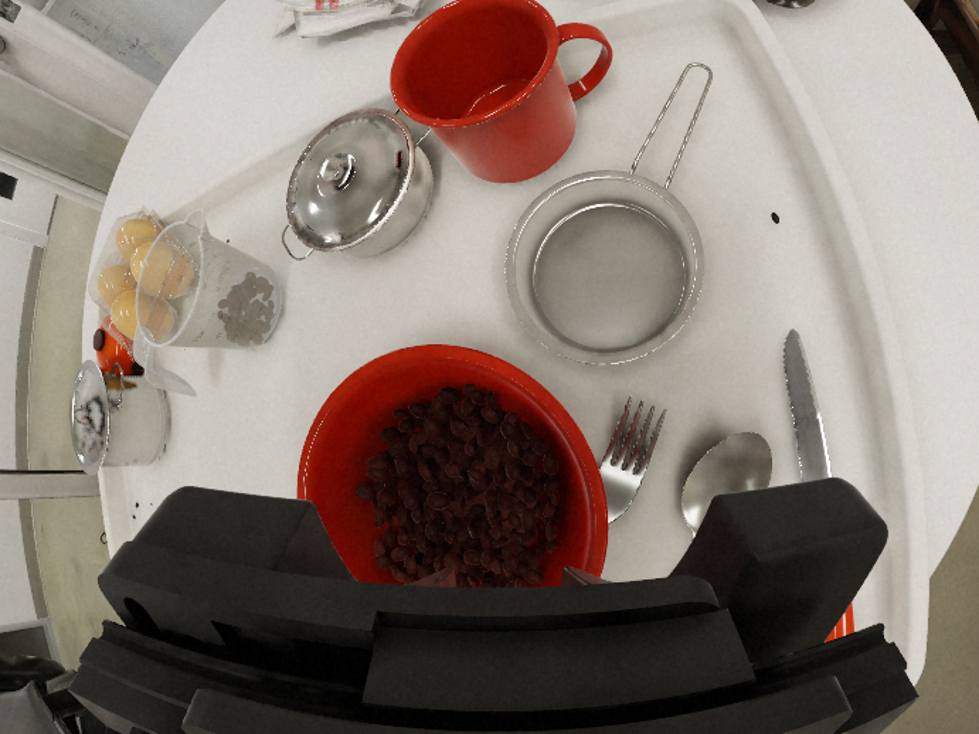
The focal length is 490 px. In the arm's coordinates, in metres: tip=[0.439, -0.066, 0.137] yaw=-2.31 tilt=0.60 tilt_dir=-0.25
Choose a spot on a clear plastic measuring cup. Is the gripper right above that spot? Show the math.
Clear plastic measuring cup: at (180, 289)
Where the gripper would land: (564, 516)
Error right in the image ~ -0.271 m
Error up in the image ~ 0.137 m
Image right, in the arm's axes = (cos(yaw), sin(yaw)) = (cos(-2.31), sin(-2.31)) = (-0.674, -0.739)
Image up, in the arm's axes = (-sin(yaw), cos(yaw)) = (0.739, -0.674)
Move = error right * image right + error up * image up = -0.271 * (-0.674, -0.739) + 0.137 * (0.739, -0.674) = (0.284, 0.108) m
Goal = tip + move = (0.439, -0.066) + (0.284, 0.108) = (0.723, 0.042) m
Distance to move = sqrt(0.284**2 + 0.108**2) = 0.304 m
Lined up (within 0.02 m)? 0.304 >= 0.02, so no
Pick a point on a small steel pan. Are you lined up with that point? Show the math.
Small steel pan: at (626, 261)
Where the gripper would land: (564, 516)
Error right in the image ~ 0.036 m
Error up in the image ~ 0.133 m
Image right, in the arm's axes = (cos(yaw), sin(yaw)) = (cos(-2.31), sin(-2.31)) = (-0.674, -0.739)
Image up, in the arm's axes = (-sin(yaw), cos(yaw)) = (0.739, -0.674)
Move = error right * image right + error up * image up = 0.036 * (-0.674, -0.739) + 0.133 * (0.739, -0.674) = (0.074, -0.116) m
Goal = tip + move = (0.439, -0.066) + (0.074, -0.116) = (0.513, -0.182) m
Distance to move = sqrt(0.074**2 + (-0.116)**2) = 0.138 m
Lined up (within 0.02 m)? 0.138 >= 0.02, so no
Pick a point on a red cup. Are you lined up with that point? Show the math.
Red cup: at (513, 67)
Where the gripper would land: (564, 516)
Error right in the image ~ -0.021 m
Error up in the image ~ 0.266 m
Image right, in the arm's axes = (cos(yaw), sin(yaw)) = (cos(-2.31), sin(-2.31)) = (-0.674, -0.739)
Image up, in the arm's axes = (-sin(yaw), cos(yaw)) = (0.739, -0.674)
Move = error right * image right + error up * image up = -0.021 * (-0.674, -0.739) + 0.266 * (0.739, -0.674) = (0.211, -0.164) m
Goal = tip + move = (0.439, -0.066) + (0.211, -0.164) = (0.650, -0.230) m
Distance to move = sqrt(0.211**2 + (-0.164)**2) = 0.267 m
Lined up (within 0.02 m)? 0.267 >= 0.02, so no
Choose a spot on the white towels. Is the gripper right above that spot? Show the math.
White towels: at (327, 9)
Where the gripper would land: (564, 516)
Error right in the image ~ -0.179 m
Error up in the image ~ 0.380 m
Image right, in the arm's axes = (cos(yaw), sin(yaw)) = (cos(-2.31), sin(-2.31)) = (-0.674, -0.739)
Image up, in the arm's axes = (-sin(yaw), cos(yaw)) = (0.739, -0.674)
Move = error right * image right + error up * image up = -0.179 * (-0.674, -0.739) + 0.380 * (0.739, -0.674) = (0.401, -0.124) m
Goal = tip + move = (0.439, -0.066) + (0.401, -0.124) = (0.840, -0.190) m
Distance to move = sqrt(0.401**2 + (-0.124)**2) = 0.420 m
Lined up (within 0.02 m)? 0.420 >= 0.02, so no
